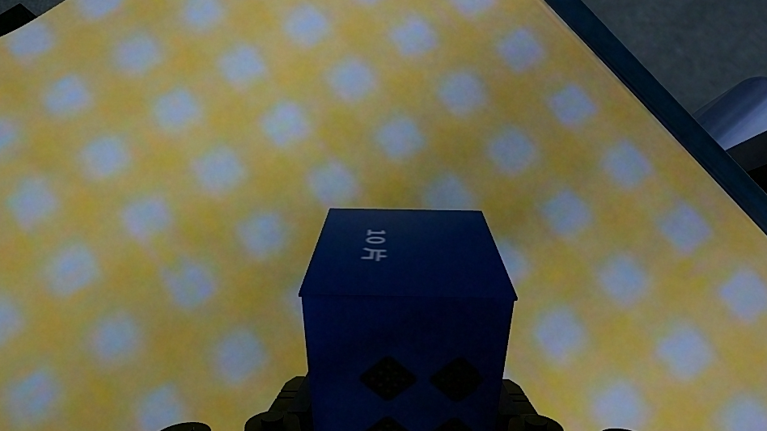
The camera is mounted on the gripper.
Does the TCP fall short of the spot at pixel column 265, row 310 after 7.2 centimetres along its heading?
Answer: Yes.
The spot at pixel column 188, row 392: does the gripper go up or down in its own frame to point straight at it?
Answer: Down.
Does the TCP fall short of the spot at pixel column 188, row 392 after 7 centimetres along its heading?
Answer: Yes.
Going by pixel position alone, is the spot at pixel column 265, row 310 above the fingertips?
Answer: Yes.
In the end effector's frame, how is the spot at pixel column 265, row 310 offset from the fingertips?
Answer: 87 millimetres to the left, 11 millimetres down, 150 millimetres forward.
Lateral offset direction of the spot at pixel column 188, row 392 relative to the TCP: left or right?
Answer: Left.
